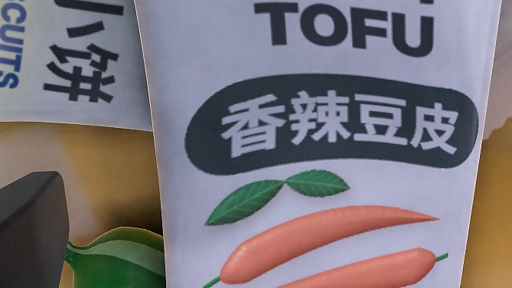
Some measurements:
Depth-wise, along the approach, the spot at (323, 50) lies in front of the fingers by 5 millimetres.
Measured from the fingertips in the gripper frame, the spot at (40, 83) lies 45 millimetres left, 11 millimetres up and 17 millimetres forward.
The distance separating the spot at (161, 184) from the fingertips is 25 millimetres.
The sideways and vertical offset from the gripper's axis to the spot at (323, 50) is 0 millimetres left and 20 millimetres up.
